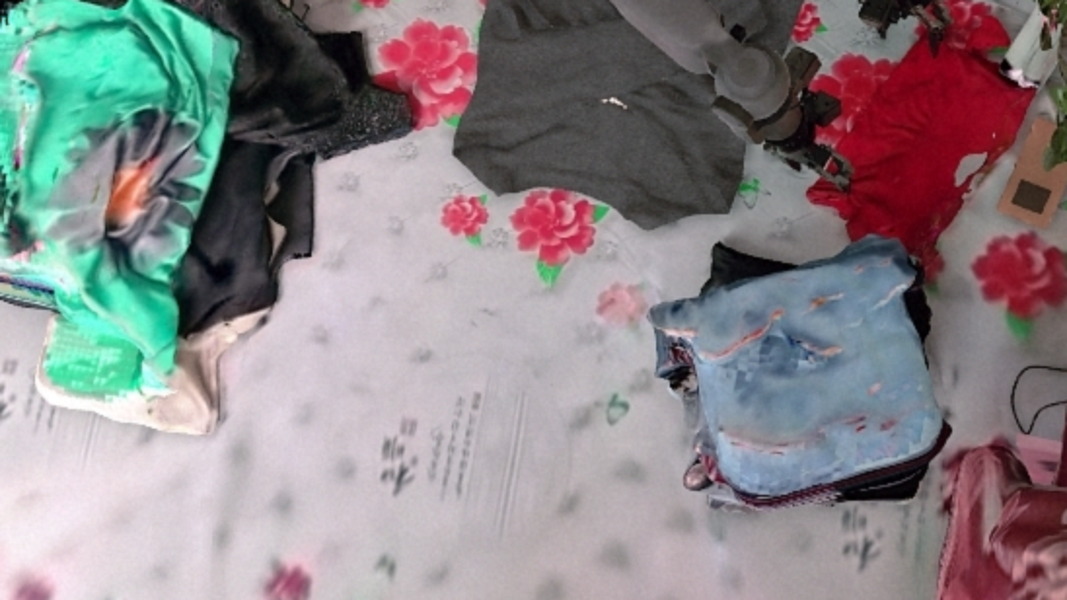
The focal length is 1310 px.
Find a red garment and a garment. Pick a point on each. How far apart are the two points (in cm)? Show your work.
Red garment: at (919, 119), depth ≈ 193.3 cm
Garment: at (69, 365), depth ≈ 204.5 cm
Offset in the image plane ≈ 135.9 cm
Depth offset = 204.5 - 193.3 = 11.2 cm
Straight-line distance = √(offset in the image plane² + depth offset²) = √(135.9² + 11.2²) = 136.4 cm
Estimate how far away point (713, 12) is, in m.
1.653
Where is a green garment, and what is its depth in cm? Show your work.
Location: (71, 189)
Opposite edges: (111, 10), (111, 334)
Apparent span = 334 - 10 = 324 px
Actual span ≈ 49.1 cm
Distance = focal length × actual span / apparent span = 1310 × 49.1 / 324 = 198.5 cm
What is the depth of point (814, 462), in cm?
154.6
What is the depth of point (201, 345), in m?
2.062
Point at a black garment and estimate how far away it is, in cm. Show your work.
Location: (281, 59)
Opposite edges: (212, 35), (409, 132)
Apparent span = √((409 - 212)² + (132 - 35)²) = 220 px
Actual span ≈ 33.1 cm
Distance = focal length × actual span / apparent span = 1310 × 33.1 / 220 = 197.1 cm
